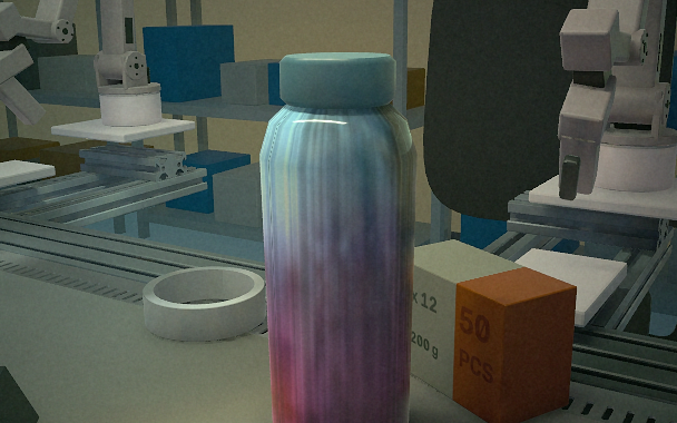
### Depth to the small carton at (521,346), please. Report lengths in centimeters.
41.1

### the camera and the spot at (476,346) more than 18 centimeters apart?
yes

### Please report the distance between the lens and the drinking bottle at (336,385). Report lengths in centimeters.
36.7

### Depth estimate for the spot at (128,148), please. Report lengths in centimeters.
109.9

